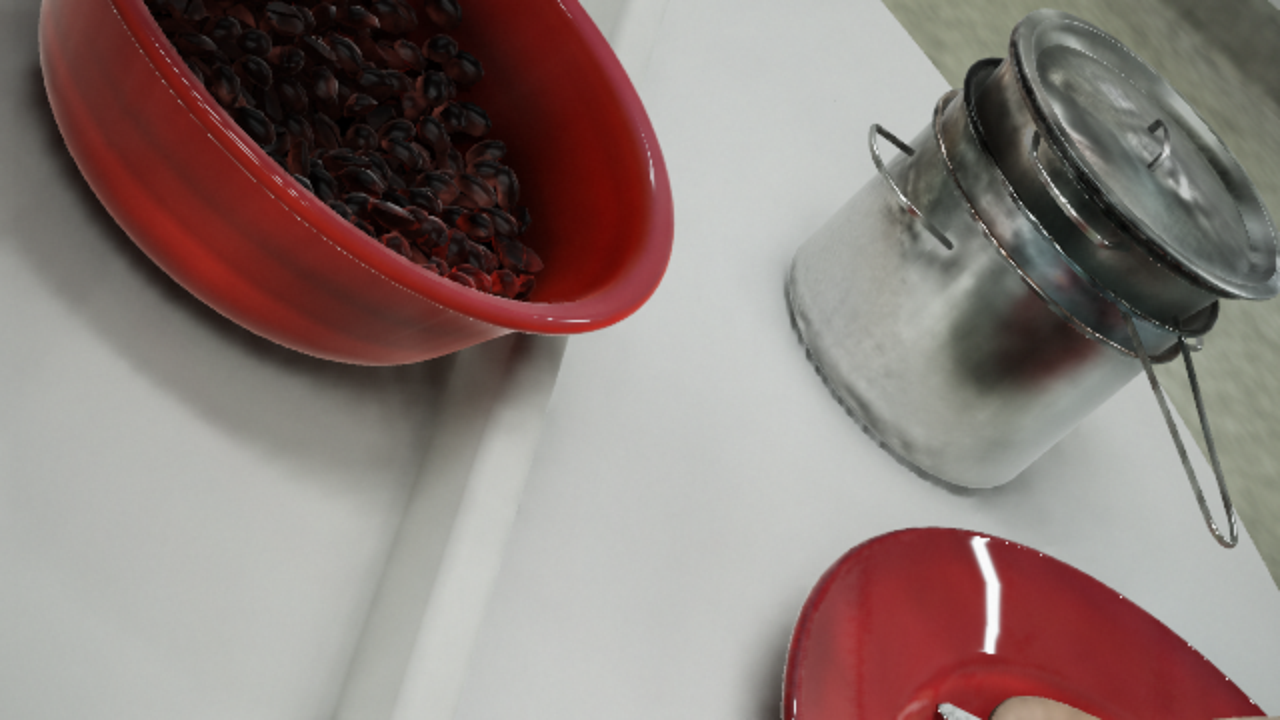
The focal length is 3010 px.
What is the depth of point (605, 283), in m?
0.65
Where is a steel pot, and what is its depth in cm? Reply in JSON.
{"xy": [1003, 195], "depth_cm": 77.8}
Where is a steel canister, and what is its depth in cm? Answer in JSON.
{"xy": [975, 351], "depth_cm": 79.2}
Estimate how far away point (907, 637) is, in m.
0.72
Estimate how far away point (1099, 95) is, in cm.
80.5
